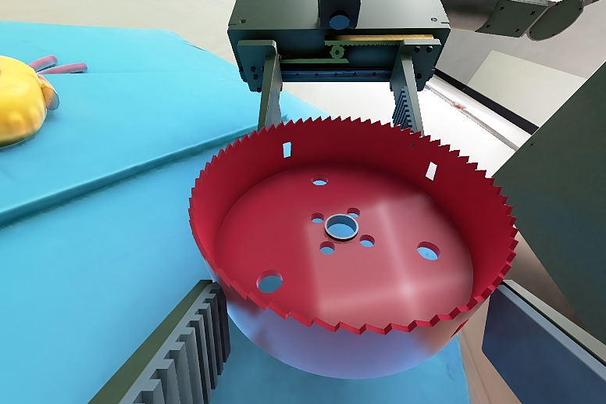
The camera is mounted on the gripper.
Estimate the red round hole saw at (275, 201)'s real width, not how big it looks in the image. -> A gripper closing on the red round hole saw at (275, 201) needs an opening of about 11.4 cm.
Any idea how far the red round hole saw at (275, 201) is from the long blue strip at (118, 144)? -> The estimated distance from the long blue strip at (118, 144) to the red round hole saw at (275, 201) is 14.0 cm.
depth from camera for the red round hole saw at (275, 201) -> Looking through the camera, the red round hole saw at (275, 201) is about 13.3 cm away.
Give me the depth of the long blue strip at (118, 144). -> The long blue strip at (118, 144) lies at roughly 18.5 cm from the camera.
